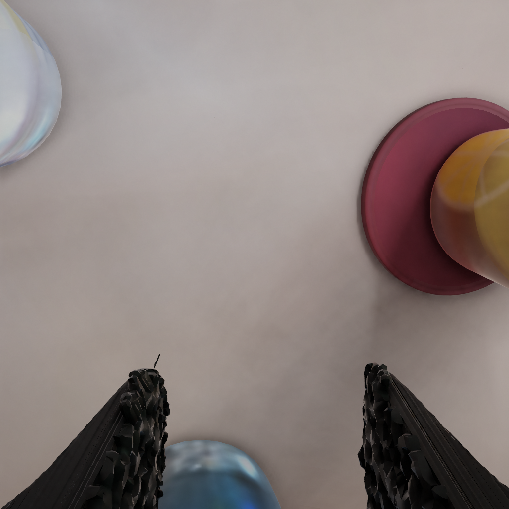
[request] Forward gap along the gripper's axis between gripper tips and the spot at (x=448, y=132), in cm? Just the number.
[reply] 17.2
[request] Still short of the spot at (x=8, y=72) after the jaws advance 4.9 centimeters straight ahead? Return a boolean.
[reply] true
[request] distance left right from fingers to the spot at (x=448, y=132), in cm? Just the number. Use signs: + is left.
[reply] -8.4
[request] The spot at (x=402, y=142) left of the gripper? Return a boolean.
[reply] false
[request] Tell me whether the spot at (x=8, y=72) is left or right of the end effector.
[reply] left
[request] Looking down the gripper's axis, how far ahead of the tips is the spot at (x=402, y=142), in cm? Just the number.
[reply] 16.7
